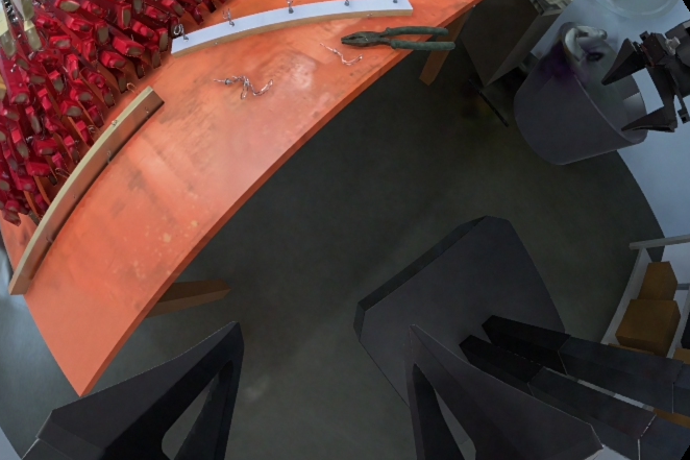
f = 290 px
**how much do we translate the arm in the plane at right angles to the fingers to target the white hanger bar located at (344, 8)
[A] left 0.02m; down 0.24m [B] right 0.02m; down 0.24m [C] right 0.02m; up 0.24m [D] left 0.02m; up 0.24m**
C

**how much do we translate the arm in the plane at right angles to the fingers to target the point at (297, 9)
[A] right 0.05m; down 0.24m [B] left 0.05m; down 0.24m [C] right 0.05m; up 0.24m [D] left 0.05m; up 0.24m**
D

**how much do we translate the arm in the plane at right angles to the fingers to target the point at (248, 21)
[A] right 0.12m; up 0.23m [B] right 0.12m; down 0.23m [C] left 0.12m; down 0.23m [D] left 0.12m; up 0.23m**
D

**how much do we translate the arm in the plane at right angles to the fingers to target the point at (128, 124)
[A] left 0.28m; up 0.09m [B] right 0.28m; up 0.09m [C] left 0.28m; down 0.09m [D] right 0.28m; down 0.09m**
A

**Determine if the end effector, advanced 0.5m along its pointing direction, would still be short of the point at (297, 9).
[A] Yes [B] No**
B

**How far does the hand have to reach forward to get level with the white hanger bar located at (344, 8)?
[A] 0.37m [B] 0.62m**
A

